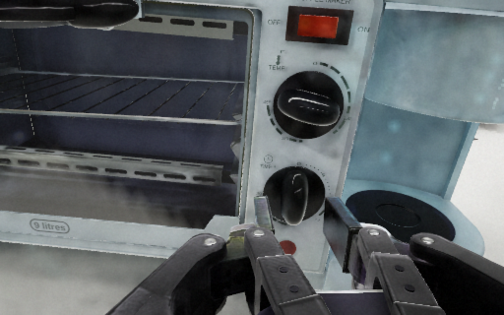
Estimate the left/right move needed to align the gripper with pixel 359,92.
Best guess: 3.4 centimeters to the right.
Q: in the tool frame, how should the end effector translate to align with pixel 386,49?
It needs 5.9 centimeters to the right and 8.5 centimeters up.
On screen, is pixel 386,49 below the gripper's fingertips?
No.
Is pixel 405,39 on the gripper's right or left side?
Looks like right.
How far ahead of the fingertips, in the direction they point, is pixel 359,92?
Approx. 1.1 centimeters.
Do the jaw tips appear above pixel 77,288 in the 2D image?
Yes.
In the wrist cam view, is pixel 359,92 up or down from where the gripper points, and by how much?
Target offset 6.3 centimeters up.
